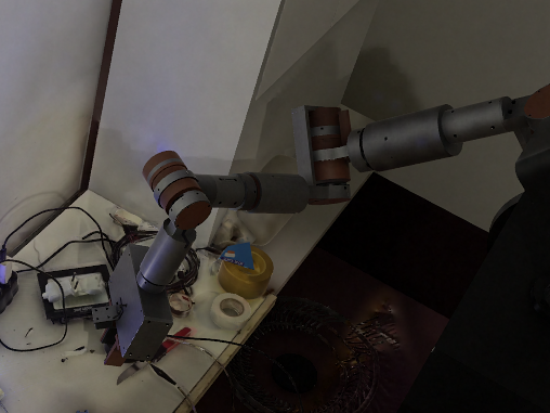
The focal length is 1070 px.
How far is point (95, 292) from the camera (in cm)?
172.4
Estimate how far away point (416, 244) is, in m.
2.235
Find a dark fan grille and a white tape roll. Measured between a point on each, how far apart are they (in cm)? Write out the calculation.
Dark fan grille: at (334, 313), depth ≈ 215.4 cm
White tape roll: at (226, 324), depth ≈ 177.0 cm
Offset in the image plane ≈ 22.4 cm
Depth offset = 215.4 - 177.0 = 38.4 cm
Straight-line distance = sqrt(offset in the image plane^2 + depth offset^2) = sqrt(22.4^2 + 38.4^2) = 44.5 cm
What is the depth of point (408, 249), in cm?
225.2
